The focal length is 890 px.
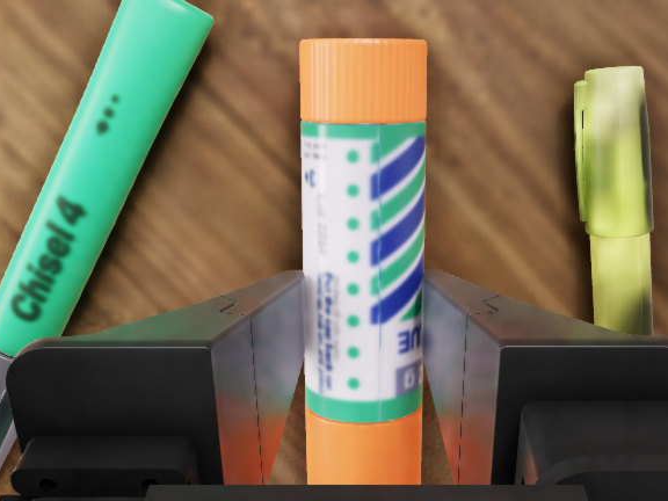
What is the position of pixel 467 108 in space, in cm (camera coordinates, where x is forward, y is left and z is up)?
(19.9, -3.0, 3.2)

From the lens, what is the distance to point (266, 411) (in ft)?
0.510

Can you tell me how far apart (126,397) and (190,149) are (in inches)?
3.52

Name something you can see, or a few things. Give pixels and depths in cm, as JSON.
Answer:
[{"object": "glue stick", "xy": [369, 326], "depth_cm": 17.9}, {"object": "olive green highlighter", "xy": [626, 271], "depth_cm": 19.1}]

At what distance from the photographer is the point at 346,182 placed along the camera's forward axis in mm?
174

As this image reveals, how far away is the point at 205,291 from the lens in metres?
0.211

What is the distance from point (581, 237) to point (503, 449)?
0.293ft

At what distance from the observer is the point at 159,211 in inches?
8.15

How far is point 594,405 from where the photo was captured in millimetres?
122

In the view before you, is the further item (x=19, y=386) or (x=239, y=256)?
(x=239, y=256)

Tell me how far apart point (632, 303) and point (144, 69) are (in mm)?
116

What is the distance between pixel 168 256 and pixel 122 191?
2.2cm

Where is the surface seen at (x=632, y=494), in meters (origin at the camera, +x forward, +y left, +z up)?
(0.107, -0.036, -0.030)

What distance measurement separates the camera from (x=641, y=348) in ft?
0.390

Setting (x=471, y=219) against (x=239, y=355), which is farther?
(x=471, y=219)

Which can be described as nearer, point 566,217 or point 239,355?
point 239,355

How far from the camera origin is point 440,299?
6.36 inches

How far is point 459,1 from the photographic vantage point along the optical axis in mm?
194
